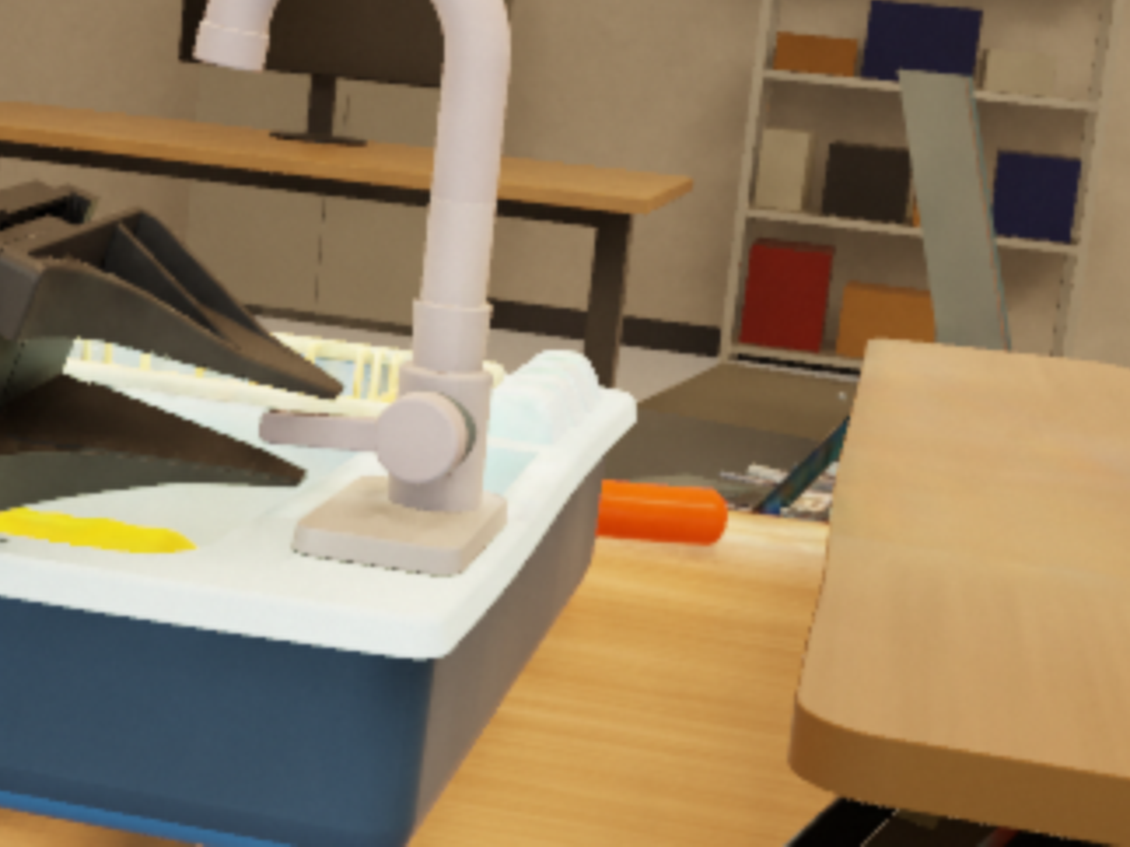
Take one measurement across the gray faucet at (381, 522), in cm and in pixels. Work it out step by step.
True span: about 5.6 cm
Endpoints: (307, 512), (495, 538)
Span in pixels = sqrt((495 - 307)^2 + (538 - 512)^2) = 190 px
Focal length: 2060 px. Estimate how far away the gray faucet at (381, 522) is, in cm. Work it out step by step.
Distance = focal length * true span / span in pixels = 2060 * 5.6 / 190 = 60.7 cm
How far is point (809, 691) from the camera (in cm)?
45.0
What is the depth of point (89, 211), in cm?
59.0
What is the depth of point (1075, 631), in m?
0.52
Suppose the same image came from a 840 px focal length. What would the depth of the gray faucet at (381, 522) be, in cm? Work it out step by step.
Distance = focal length * true span / span in pixels = 840 * 5.6 / 190 = 24.8 cm
